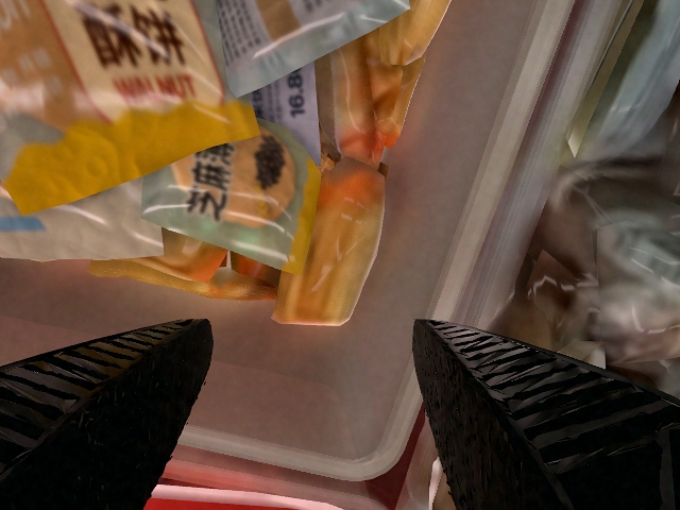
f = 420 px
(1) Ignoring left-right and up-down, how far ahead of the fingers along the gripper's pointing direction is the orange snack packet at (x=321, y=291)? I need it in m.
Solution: 0.127 metres.
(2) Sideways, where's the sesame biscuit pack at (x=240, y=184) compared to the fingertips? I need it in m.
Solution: Left by 0.042 metres.
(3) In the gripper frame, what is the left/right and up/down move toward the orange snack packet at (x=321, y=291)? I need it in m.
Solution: Left by 0.004 metres; down by 0.041 metres.
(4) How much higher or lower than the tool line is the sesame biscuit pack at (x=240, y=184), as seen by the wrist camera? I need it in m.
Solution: Up by 0.021 metres.
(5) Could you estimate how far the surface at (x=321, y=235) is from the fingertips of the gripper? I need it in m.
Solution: 0.129 metres.
